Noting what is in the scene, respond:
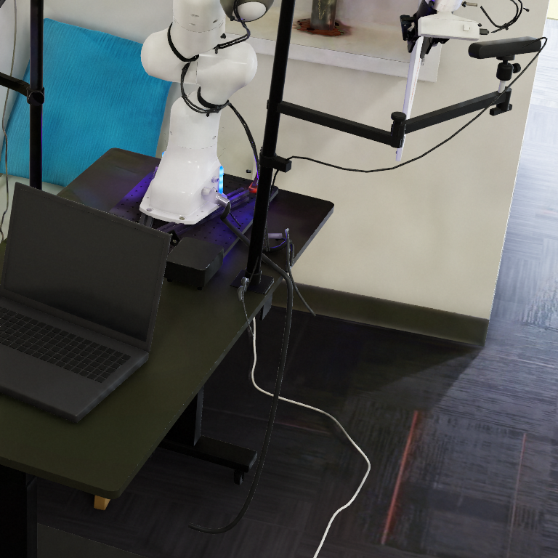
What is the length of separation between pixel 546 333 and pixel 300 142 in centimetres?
103.1

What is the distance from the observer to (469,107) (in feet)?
9.279

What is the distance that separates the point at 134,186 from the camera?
3.383 metres

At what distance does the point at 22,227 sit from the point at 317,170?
1.596 m

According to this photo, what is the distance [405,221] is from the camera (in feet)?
14.071

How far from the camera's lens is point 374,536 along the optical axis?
11.878ft

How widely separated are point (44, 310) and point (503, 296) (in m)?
2.231

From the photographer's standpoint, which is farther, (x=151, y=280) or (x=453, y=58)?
(x=453, y=58)

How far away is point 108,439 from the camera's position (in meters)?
2.546

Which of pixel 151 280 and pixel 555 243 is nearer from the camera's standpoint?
pixel 151 280

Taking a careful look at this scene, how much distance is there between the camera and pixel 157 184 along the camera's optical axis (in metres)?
3.184

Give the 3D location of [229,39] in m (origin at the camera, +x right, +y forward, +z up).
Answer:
(-0.109, 3.101, 0.525)

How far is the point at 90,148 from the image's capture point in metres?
4.115

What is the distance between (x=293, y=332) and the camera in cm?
441.5

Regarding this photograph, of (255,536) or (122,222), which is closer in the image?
(122,222)

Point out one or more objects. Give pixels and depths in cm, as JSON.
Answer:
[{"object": "laptop", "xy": [89, 260], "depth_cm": 277.0}, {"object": "valve", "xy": [326, 11], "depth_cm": 415.7}]

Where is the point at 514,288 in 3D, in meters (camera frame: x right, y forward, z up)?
(0.792, 4.762, -0.033)

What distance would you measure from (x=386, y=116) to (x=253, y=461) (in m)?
1.106
